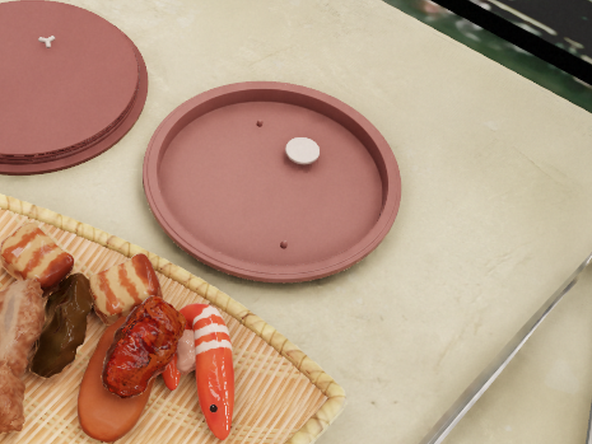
The 3D distance between the dusty red round lid at (7, 80) and the long reddish-brown meat at (18, 328) comes to eighteen centimetres.
The dusty red round disc at (310, 177) lies at a distance from pixel (355, 136) of about four centimetres.
For the long reddish-brown meat at (18, 328) versus the dusty red round disc at (310, 177), the deeper object is the dusty red round disc.
From the viewpoint of this photo, the dusty red round lid at (7, 80) is fifty-six centimetres away.
The estimated distance from pixel (326, 284) to pixel (340, 178) is seven centimetres.
The distance from the camera to pixel (326, 284) is fifty-one centimetres.
